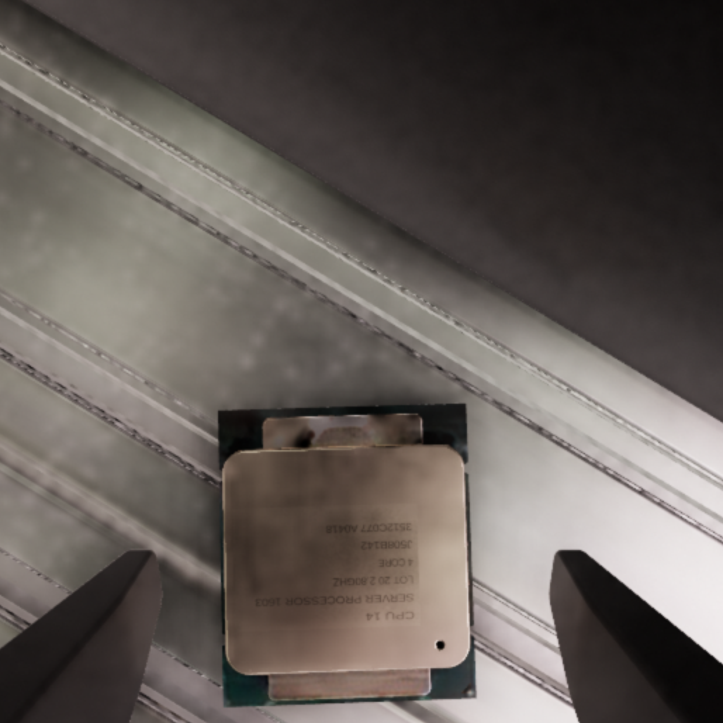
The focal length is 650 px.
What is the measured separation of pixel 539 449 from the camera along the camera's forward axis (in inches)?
4.74

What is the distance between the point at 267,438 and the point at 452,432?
1.31 inches

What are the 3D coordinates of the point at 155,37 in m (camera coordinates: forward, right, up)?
(0.099, -0.031, 0.049)

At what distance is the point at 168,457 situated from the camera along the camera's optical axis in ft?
0.39

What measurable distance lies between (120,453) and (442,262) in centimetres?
6.9

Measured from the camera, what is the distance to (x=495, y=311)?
12.2 cm

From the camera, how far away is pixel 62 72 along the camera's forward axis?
0.12 metres

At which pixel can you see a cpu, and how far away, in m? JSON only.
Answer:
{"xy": [332, 533], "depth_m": 0.114}

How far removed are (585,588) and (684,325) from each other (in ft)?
0.13

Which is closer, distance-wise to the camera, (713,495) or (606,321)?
(606,321)

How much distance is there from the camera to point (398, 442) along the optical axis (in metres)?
0.12

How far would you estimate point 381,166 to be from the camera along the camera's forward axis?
9.6cm

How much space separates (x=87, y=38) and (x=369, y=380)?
82 millimetres

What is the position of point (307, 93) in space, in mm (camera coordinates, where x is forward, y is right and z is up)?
(86, -7, 35)

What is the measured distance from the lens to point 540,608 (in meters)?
0.12

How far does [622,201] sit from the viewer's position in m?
0.07

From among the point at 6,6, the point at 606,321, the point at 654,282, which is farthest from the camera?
the point at 6,6

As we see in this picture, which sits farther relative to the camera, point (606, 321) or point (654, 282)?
point (606, 321)
